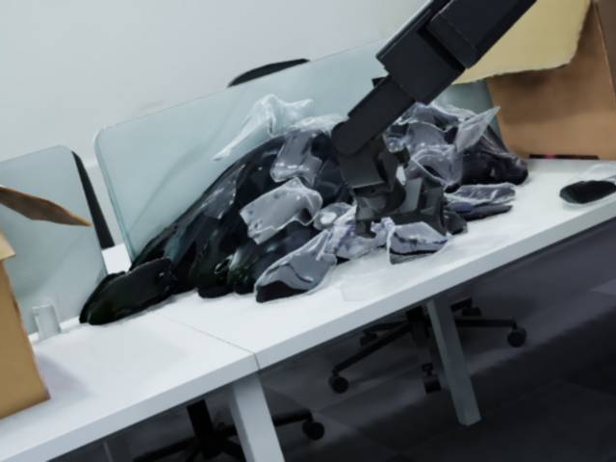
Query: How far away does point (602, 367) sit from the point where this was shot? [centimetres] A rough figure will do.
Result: 331 cm
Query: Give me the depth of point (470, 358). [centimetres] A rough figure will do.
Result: 367 cm
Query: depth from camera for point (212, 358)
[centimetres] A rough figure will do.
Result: 175 cm
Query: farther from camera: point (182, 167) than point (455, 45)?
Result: Yes
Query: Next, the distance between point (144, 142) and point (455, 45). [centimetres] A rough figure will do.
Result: 73 cm
